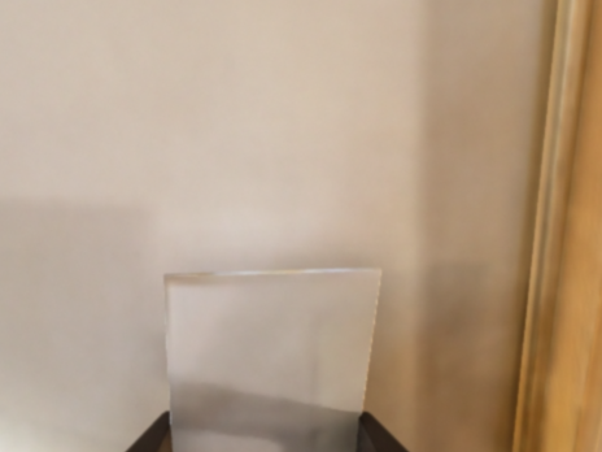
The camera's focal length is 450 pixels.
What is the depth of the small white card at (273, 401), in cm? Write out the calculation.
Actual size ≈ 4.1 cm
Opposite edges: (169, 401), (363, 401)
Apparent size = 363 - 169 = 194 px
Depth = focal length × actual size / apparent size = 450 × 4.1 / 194 = 9.5 cm
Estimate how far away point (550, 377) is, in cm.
11.7
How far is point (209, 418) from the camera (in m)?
0.094
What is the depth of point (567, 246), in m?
0.104
